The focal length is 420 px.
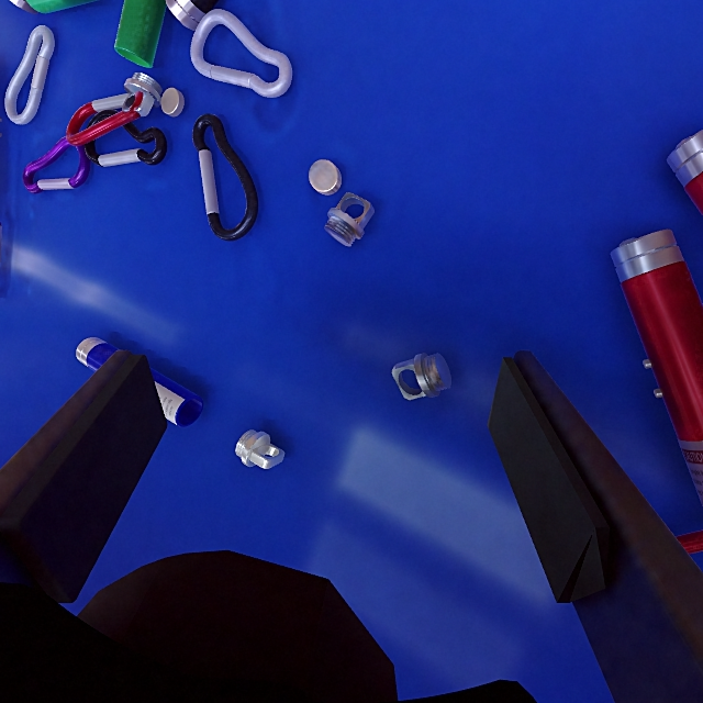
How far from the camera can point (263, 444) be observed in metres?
0.147

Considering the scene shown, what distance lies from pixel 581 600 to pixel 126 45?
207 mm

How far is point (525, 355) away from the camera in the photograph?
0.298 feet

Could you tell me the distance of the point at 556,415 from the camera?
7.5 centimetres

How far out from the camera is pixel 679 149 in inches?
3.54

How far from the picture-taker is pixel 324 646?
0.016m

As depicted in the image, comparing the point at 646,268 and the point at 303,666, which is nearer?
the point at 303,666

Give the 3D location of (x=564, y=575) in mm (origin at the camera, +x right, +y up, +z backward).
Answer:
(33, -35, -66)

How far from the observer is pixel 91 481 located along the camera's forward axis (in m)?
0.074

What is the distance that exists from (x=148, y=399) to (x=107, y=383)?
0.040ft

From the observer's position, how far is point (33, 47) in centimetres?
19.1

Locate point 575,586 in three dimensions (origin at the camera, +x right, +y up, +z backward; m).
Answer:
(0.035, -0.037, -0.066)

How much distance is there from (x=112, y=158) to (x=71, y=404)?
5.39 inches

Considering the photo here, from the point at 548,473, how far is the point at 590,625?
0.073 feet

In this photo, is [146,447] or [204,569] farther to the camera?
[146,447]

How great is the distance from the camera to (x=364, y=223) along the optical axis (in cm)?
12.6

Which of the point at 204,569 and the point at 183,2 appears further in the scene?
the point at 183,2
